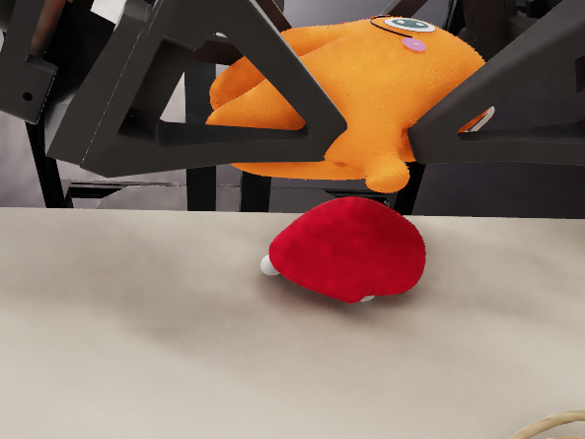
The red plush toy at x=354, y=259 and pixel x=195, y=29 sit about 14cm from each other.
Taking the red plush toy at x=354, y=259 as the reference, pixel x=476, y=255 is farther away by 6cm.
The 3D distance between pixel x=351, y=402 and pixel x=160, y=405 comes to 8cm.
Pixel x=160, y=405 sits 20cm from the camera.
